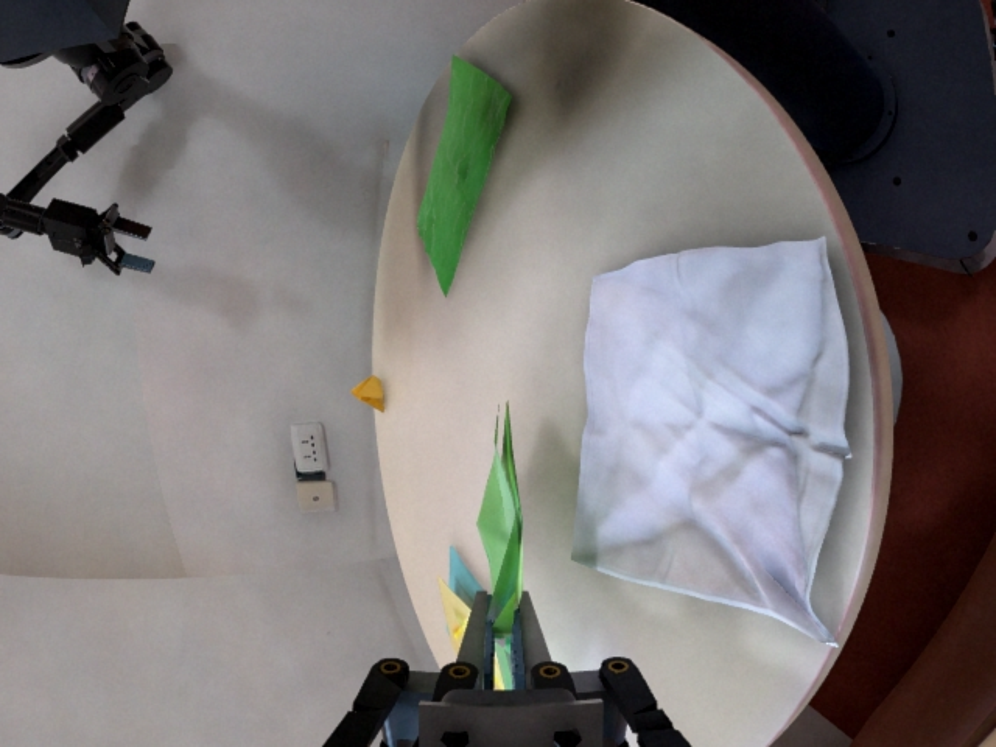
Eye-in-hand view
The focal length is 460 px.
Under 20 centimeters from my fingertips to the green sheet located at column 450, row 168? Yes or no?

no

